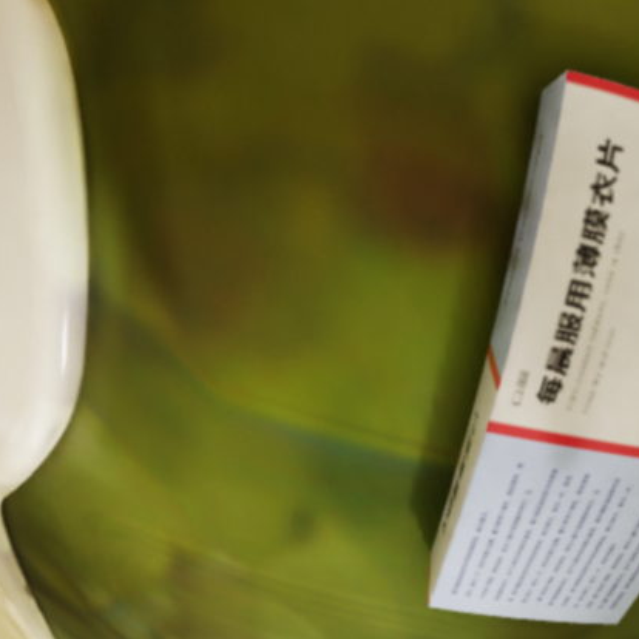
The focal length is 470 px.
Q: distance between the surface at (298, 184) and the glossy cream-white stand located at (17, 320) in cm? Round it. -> 10 cm
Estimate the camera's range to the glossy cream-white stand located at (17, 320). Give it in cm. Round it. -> 13 cm
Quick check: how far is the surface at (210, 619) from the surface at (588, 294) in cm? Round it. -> 20 cm
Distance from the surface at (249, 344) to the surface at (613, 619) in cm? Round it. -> 14 cm
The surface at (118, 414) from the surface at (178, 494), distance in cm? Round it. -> 3 cm
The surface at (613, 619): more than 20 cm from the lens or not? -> no
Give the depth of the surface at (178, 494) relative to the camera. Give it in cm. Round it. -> 15 cm
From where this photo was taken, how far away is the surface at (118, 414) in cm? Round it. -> 15 cm
